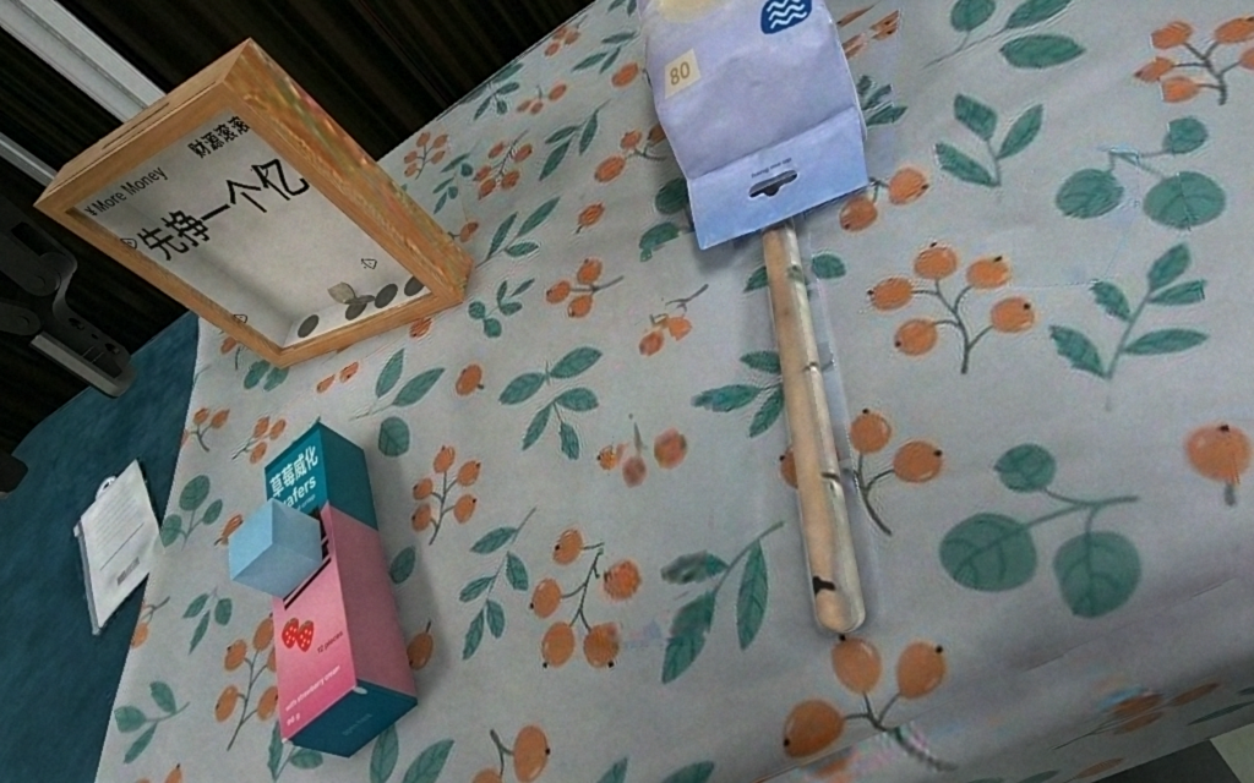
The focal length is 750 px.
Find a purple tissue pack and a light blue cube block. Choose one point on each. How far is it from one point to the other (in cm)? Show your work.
Purple tissue pack: pixel (791, 91), depth ≈ 41.1 cm
Light blue cube block: pixel (283, 552), depth ≈ 41.6 cm
Offset in the image plane ≈ 38.1 cm
Depth offset = 41.6 − 41.1 = 0.5 cm
Straight-line distance = √(offset in the image plane² + depth offset²) = √(38.1² + 0.5²) = 38.1 cm
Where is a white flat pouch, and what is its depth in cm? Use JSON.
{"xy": [118, 567], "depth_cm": 64.0}
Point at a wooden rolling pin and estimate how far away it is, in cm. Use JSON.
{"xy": [805, 400], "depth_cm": 35.4}
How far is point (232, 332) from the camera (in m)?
0.641
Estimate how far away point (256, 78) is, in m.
0.458
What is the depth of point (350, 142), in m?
0.517
